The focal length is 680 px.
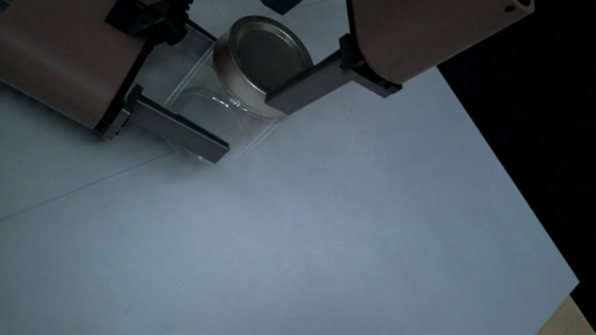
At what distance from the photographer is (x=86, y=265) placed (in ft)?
1.44

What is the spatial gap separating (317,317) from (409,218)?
0.16 metres

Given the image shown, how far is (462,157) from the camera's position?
0.72 m

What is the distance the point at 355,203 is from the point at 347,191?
13 millimetres

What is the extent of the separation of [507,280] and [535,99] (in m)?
0.86

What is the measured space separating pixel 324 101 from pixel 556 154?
3.113 ft

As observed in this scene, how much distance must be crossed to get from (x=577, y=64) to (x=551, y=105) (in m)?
0.10

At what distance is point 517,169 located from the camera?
1519 mm

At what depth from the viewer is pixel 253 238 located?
524mm

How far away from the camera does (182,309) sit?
0.46 metres

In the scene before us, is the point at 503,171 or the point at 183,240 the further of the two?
the point at 503,171

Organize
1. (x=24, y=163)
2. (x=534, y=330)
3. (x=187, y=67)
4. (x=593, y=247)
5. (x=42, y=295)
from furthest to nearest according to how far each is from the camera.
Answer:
(x=593, y=247), (x=534, y=330), (x=187, y=67), (x=24, y=163), (x=42, y=295)

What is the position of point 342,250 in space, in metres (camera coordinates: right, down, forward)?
(0.037, 0.070, 0.570)

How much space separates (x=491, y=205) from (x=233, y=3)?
0.34m

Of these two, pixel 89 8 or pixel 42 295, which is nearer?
pixel 42 295

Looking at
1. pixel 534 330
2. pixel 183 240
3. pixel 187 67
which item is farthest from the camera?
pixel 534 330

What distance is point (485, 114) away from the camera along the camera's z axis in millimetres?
1538

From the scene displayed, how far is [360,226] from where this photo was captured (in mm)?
595

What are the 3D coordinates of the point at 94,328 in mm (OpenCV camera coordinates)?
(-127, 101, 425)

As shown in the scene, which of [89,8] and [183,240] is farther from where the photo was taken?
[183,240]

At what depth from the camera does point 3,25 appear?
41.6 centimetres

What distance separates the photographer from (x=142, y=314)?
0.45 metres

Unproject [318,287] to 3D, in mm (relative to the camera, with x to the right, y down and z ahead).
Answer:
(16, 95, 538)
